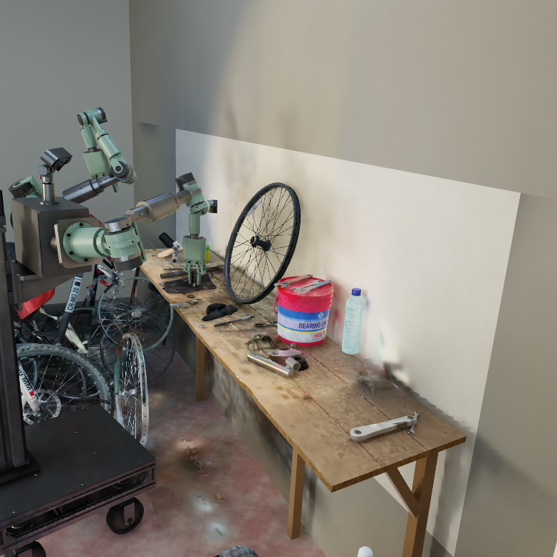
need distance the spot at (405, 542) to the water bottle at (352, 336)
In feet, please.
2.1 feet
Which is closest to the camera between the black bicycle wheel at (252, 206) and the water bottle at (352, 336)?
The water bottle
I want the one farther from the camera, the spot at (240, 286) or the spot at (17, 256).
The spot at (240, 286)
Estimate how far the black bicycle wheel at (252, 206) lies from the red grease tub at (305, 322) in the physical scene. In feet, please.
2.5 feet
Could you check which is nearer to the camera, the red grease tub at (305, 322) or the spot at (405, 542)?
The spot at (405, 542)
